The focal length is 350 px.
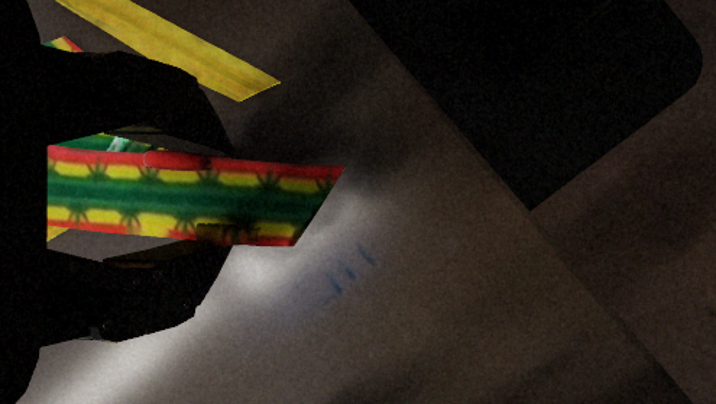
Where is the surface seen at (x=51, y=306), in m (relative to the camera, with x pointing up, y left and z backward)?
(-0.028, 0.082, -0.093)

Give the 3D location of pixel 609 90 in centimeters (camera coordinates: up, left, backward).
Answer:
(20.1, -45.4, -63.0)

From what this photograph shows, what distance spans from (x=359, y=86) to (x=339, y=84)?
0.014 metres

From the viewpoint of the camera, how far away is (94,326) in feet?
0.333

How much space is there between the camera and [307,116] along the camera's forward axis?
0.800 ft

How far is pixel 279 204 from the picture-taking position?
193 mm

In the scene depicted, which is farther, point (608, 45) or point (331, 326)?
point (608, 45)

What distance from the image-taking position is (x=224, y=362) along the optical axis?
0.248 metres

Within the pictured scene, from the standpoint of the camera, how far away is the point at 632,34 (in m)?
0.628

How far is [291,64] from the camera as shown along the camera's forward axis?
0.244 metres

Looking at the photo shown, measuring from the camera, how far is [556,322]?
240mm

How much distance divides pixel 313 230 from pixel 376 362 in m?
0.103

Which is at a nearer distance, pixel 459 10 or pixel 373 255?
pixel 373 255

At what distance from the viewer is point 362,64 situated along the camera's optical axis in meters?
0.242

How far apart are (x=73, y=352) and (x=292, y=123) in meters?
0.230

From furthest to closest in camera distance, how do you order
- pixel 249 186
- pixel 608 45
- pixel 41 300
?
pixel 608 45 > pixel 249 186 > pixel 41 300

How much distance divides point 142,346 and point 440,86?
589mm

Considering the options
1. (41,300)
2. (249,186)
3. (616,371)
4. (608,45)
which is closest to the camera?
(41,300)

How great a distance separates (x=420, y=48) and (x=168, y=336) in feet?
1.966

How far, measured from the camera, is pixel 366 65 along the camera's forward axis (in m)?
0.242

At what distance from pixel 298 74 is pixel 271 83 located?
0.066ft

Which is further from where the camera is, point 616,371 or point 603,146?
point 603,146

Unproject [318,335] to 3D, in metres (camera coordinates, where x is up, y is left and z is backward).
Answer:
(-0.094, 0.028, -0.246)
